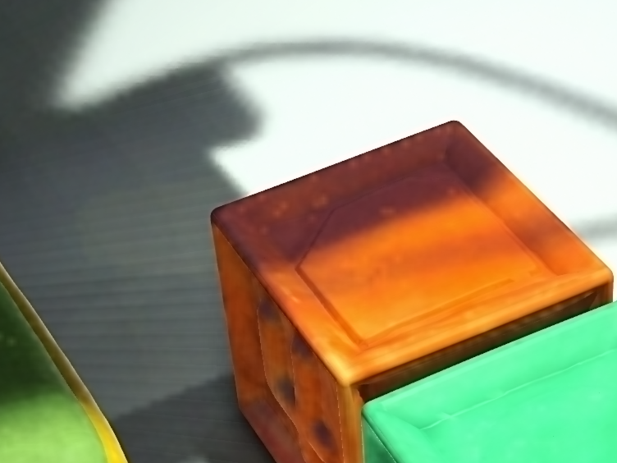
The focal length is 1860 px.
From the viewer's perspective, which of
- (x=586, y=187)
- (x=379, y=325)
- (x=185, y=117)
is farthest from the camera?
(x=185, y=117)

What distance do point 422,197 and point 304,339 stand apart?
0.143ft

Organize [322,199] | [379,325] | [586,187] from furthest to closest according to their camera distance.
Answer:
[586,187], [322,199], [379,325]

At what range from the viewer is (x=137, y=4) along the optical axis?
49.8cm

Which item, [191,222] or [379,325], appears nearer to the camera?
[379,325]

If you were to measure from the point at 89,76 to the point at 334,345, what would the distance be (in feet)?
0.60

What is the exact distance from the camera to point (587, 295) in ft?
1.05

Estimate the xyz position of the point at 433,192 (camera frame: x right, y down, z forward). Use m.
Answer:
(0.023, -0.007, 0.343)

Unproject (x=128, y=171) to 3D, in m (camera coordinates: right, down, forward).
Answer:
(-0.043, -0.014, 0.441)

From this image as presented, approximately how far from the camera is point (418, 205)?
1.116 feet

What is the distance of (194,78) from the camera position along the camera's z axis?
46.9 centimetres

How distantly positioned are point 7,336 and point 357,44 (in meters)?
0.21

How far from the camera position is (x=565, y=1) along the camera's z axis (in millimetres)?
483

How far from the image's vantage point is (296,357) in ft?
1.08

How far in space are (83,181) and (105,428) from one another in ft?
0.58

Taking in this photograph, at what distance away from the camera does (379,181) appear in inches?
13.71

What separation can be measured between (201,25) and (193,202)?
0.07 m

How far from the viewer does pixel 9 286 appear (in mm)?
293

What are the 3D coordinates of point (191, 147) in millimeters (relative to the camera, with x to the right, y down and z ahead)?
(-28, -20, 446)

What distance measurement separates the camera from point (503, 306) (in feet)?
1.03

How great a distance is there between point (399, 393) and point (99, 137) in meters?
0.17

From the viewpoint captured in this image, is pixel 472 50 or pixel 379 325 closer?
pixel 379 325

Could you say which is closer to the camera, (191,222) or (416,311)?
(416,311)
